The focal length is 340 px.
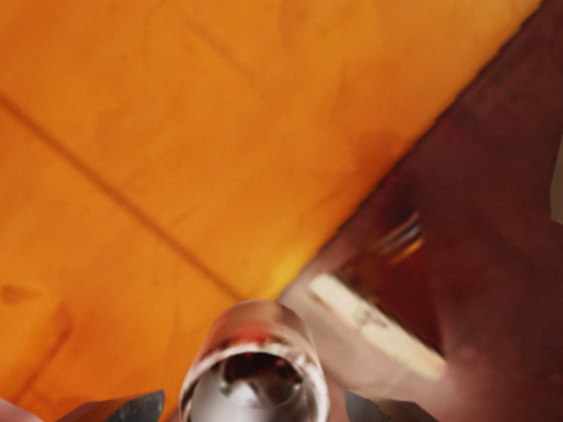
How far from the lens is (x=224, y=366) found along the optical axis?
14.7cm

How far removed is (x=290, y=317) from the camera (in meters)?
0.144

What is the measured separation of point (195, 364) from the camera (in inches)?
4.40

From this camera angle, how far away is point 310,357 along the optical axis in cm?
11.8

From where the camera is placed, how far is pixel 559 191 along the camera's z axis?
0.504 ft

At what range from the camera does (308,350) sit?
0.122 meters

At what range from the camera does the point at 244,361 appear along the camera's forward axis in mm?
148

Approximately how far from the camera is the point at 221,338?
0.118 meters

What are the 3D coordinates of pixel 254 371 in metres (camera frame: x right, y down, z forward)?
(-0.013, 0.074, 0.148)

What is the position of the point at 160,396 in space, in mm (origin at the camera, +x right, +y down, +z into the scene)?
(-44, 66, 114)

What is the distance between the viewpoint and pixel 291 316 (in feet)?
0.483
